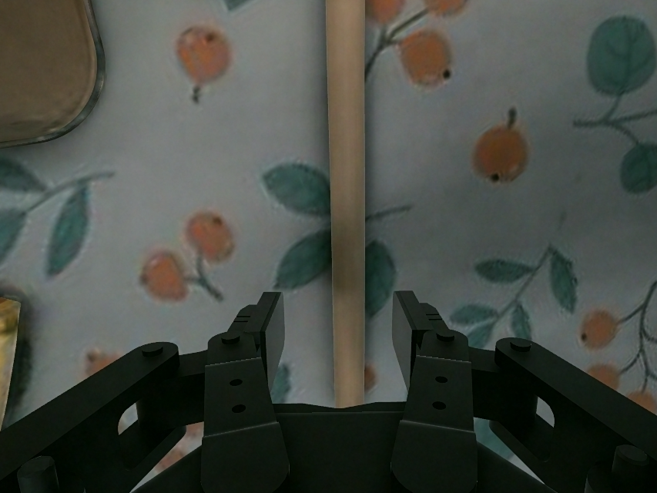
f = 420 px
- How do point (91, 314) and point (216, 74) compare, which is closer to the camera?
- Point (216, 74) is nearer the lens.
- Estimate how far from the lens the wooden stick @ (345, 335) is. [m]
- About 0.194 m.
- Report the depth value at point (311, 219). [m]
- 0.197 m.
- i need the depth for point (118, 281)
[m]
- Close to 0.206 m.
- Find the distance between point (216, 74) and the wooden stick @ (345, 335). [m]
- Somewhere around 0.129 m.
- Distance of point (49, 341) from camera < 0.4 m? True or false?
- True
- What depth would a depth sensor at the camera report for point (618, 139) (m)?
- 0.185 m, roughly.
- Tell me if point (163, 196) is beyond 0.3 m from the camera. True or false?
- False
